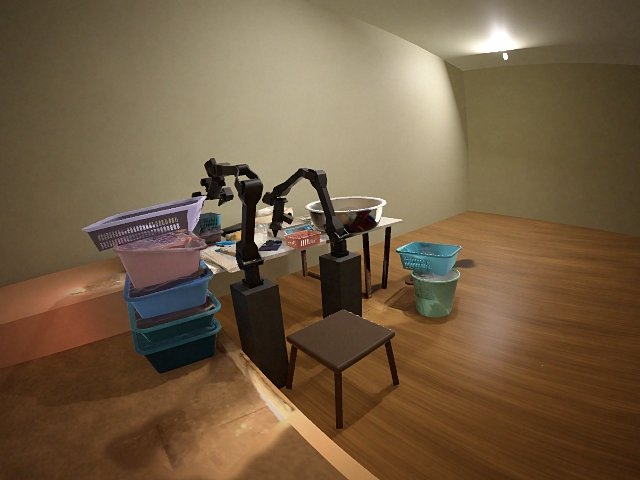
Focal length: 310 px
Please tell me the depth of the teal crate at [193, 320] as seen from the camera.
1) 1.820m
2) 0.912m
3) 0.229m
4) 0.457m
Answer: 2)
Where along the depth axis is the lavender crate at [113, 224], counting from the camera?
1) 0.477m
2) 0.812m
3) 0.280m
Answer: 2)
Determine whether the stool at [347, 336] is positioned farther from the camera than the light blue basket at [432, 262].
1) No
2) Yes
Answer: 1)
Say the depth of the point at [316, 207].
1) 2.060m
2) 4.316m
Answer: 1)
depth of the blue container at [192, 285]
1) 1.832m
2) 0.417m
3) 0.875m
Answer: 3)
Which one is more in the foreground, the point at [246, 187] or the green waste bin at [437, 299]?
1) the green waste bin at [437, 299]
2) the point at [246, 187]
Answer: 2)
